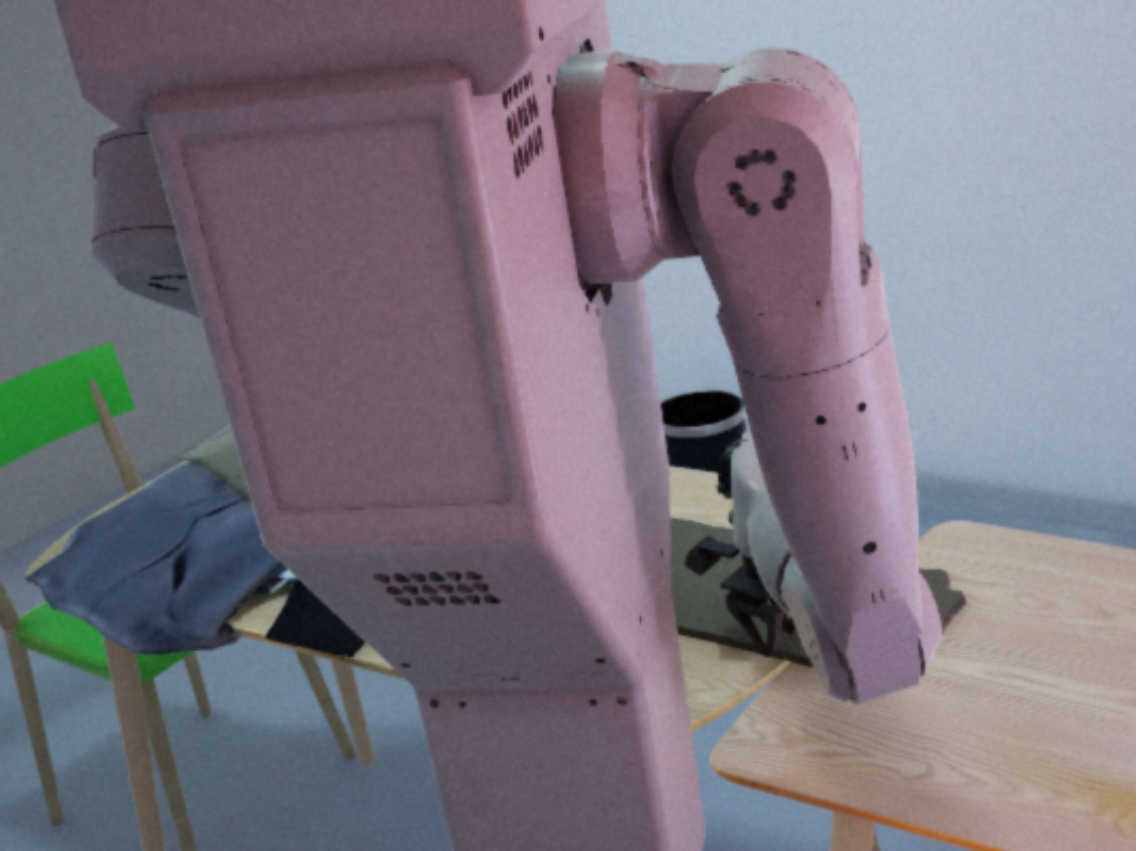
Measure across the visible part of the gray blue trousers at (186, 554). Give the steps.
Real span ~ 26.9 cm
Edges: (104, 635), (244, 500)
Span in pixels = sqrt((244 - 104)**2 + (635 - 500)**2) = 194 px
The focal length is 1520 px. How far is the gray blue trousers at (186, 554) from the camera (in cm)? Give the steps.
Depth = focal length * real span / span in pixels = 1520 * 26.9 / 194 = 210.8 cm
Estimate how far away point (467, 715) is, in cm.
118.8
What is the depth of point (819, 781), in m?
1.538
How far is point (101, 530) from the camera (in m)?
2.215
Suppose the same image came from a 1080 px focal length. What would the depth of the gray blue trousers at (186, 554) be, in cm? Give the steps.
Depth = focal length * real span / span in pixels = 1080 * 26.9 / 194 = 149.8 cm
